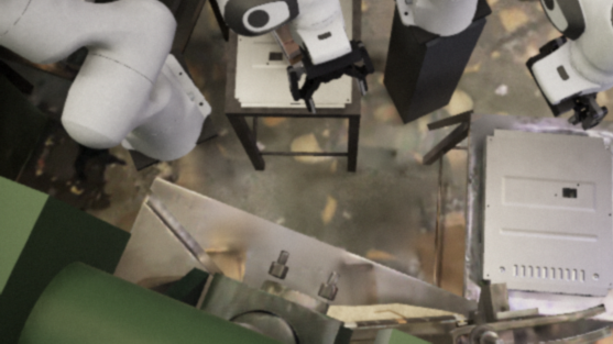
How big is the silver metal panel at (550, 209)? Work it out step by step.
Physical span ≈ 29.9 cm
Edge pixels: (548, 291), (552, 134)
Span in the image = √((552 - 548)² + (291 - 134)²) = 157 px
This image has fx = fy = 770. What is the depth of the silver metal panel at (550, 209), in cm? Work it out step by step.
Distance = focal length × physical span / span in the image = 770 × 29.9 / 157 = 146.6 cm
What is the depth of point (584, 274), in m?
1.41
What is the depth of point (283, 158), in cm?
214.9
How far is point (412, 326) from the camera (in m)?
1.10
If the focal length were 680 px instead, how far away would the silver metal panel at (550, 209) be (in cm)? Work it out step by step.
Distance = focal length × physical span / span in the image = 680 × 29.9 / 157 = 129.5 cm
